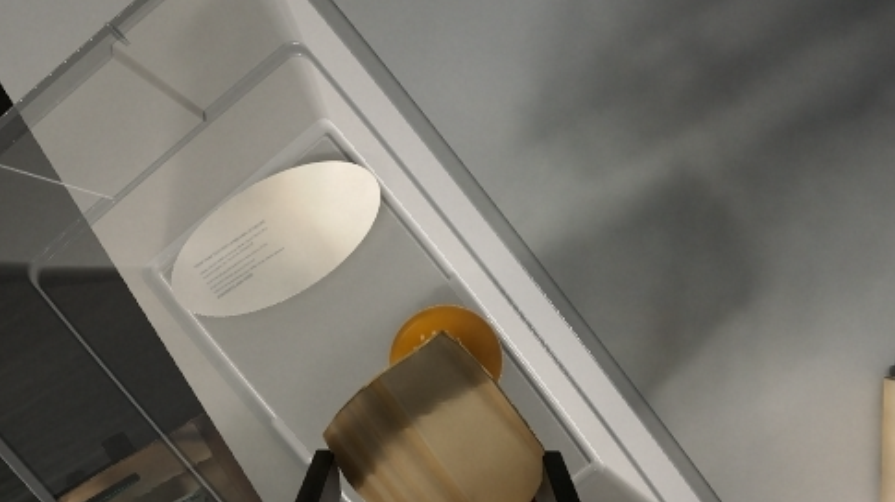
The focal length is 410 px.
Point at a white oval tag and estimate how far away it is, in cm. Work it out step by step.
Pixel: (310, 202)
Edges: (171, 290), (379, 186)
Apparent size = √((379 - 171)² + (290 - 186)²) = 233 px
Physical size ≈ 14.5 cm
Distance = focal length × physical size / apparent size = 410 × 14.5 / 233 = 25.5 cm
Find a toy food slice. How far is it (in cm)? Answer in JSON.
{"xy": [432, 477], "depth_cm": 14.0}
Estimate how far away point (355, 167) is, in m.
0.25
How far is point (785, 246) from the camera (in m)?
0.26
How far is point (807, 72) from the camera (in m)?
0.25
